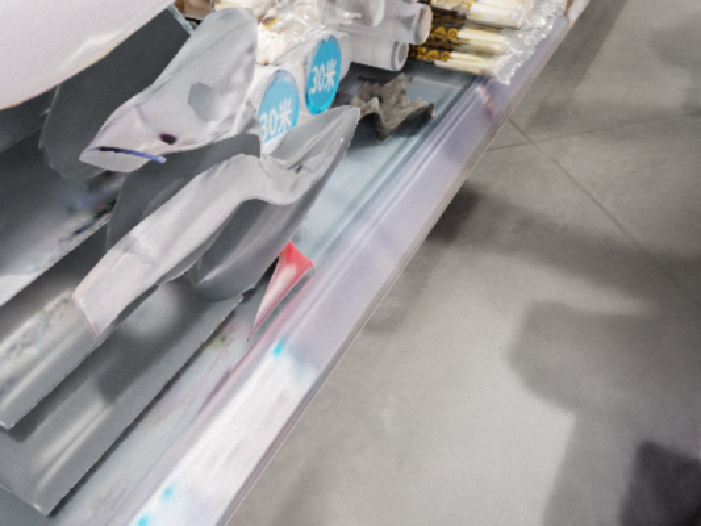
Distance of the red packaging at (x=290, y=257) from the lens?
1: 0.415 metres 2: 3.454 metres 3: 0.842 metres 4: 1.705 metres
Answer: 1
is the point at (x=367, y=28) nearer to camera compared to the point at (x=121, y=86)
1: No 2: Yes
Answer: 1
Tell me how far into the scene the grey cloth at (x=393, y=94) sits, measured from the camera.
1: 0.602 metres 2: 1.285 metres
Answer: 1
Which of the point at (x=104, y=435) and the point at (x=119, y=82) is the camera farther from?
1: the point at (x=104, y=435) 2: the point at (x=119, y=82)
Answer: 1
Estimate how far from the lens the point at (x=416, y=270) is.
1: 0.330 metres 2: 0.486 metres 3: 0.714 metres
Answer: 3
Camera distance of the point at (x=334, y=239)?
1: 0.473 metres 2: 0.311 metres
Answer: 1
